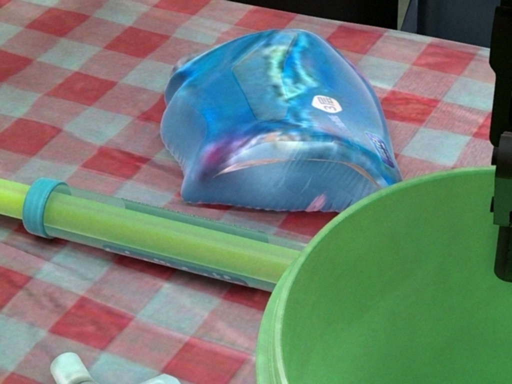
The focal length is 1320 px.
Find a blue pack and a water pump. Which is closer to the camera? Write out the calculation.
Blue pack: pixel (219, 121), depth ≈ 68.7 cm
Water pump: pixel (239, 249), depth ≈ 61.9 cm
Compare the depths: 61.9 < 68.7
Closer to the camera: water pump
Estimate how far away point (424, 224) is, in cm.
43.1
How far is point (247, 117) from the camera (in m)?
0.681
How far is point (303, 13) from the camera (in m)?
1.028
